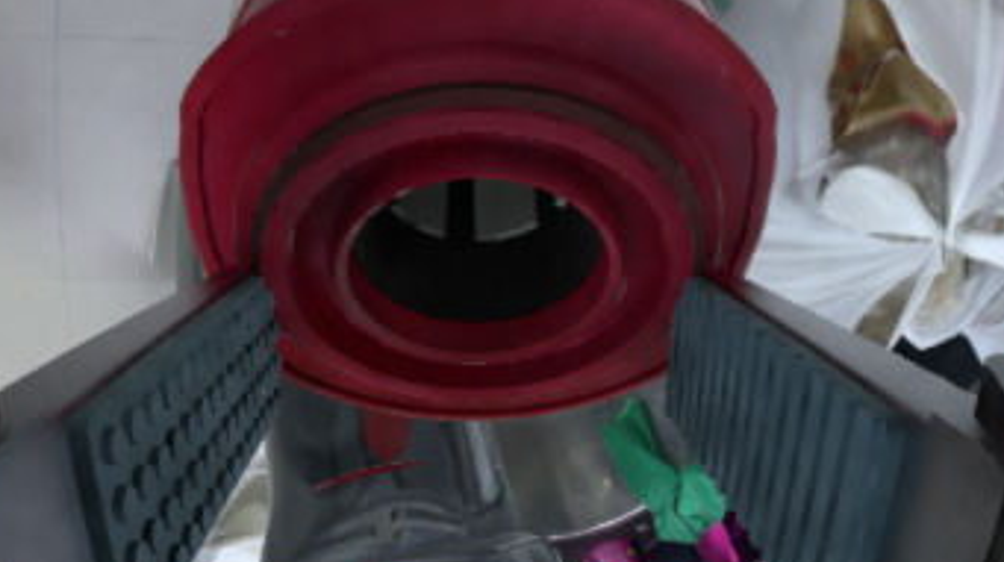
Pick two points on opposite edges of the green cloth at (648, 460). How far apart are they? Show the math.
Physical size: about 17.5 cm
Edge pixels: (612, 415), (705, 532)
Apparent size = sqrt((705 - 612)^2 + (532 - 415)^2) = 149 px
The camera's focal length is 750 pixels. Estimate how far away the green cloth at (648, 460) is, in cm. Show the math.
Distance = focal length * physical size / apparent size = 750 * 17.5 / 149 = 88.1 cm
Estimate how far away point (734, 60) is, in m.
0.078
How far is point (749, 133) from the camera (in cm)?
8.8
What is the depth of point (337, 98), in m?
0.080
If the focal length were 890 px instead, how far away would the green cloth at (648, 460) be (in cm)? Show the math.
Distance = focal length * physical size / apparent size = 890 * 17.5 / 149 = 104.5 cm
